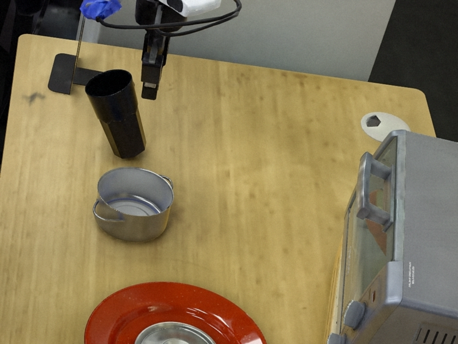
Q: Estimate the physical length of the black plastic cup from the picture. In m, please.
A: roughly 0.14 metres
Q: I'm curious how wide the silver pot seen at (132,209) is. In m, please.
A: roughly 0.11 metres
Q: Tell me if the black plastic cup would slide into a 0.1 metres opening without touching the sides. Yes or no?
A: yes
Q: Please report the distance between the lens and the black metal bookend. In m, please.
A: roughly 2.39 metres
